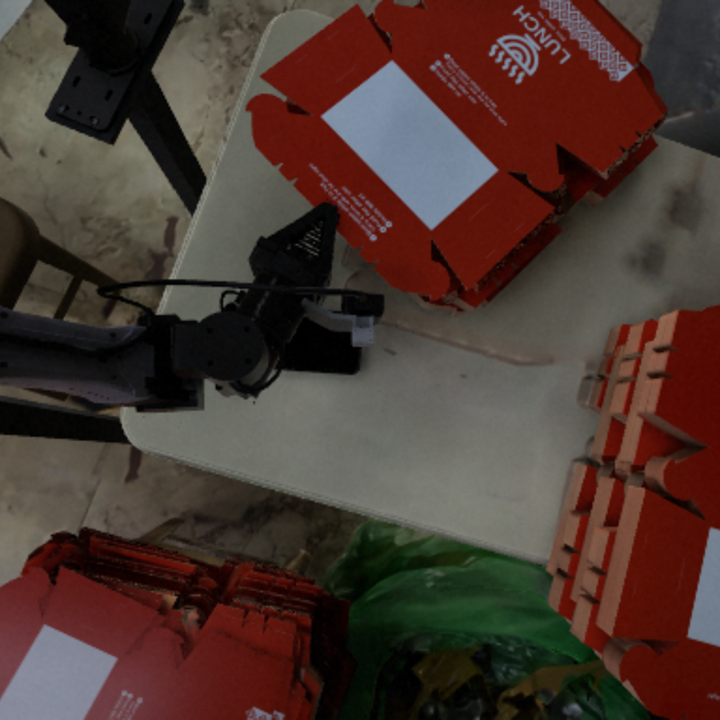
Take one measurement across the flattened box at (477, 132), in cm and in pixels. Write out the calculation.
Physical size ≈ 28.1 cm
Opposite edges: (375, 14), (547, 213)
Apparent size = sqrt((547 - 375)^2 + (213 - 14)^2) = 263 px
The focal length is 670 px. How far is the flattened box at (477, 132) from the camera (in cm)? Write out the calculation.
Depth = focal length * physical size / apparent size = 670 * 28.1 / 263 = 71.6 cm
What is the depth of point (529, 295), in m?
0.86
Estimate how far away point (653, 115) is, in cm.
75.9
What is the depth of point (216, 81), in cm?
159.2
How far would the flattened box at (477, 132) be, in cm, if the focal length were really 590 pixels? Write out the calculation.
Depth = focal length * physical size / apparent size = 590 * 28.1 / 263 = 63.0 cm
